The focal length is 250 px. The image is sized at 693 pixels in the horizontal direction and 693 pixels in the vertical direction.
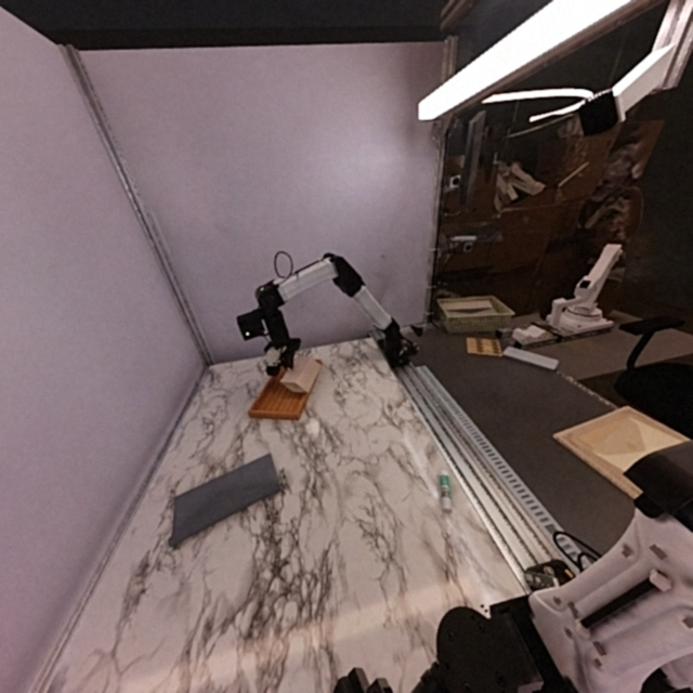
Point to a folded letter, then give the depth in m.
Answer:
(308,365), 0.850 m

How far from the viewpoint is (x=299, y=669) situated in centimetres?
34.2

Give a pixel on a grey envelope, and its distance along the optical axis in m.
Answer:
(210, 495), 0.559 m

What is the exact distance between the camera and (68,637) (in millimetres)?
397

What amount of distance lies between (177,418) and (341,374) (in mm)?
559

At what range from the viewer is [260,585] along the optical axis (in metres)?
0.42

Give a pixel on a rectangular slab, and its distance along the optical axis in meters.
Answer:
(535, 358), 0.880 meters

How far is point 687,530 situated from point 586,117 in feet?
1.83

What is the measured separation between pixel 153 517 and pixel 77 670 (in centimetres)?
20.5

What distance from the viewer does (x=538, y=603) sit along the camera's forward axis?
228 mm

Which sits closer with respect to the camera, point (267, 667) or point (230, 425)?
point (267, 667)

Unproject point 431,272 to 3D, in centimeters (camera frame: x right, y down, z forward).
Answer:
(37.2, -32.4, 108.3)

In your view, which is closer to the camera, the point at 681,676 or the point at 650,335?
the point at 681,676

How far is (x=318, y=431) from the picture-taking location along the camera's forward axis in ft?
2.28

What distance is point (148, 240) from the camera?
0.83 m

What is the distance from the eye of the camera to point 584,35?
0.43 meters

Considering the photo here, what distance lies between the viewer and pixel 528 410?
69.7 cm

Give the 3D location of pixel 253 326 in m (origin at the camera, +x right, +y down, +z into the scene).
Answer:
(-0.260, -0.056, 0.696)

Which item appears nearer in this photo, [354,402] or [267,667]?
[267,667]

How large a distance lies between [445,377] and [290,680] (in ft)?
2.46
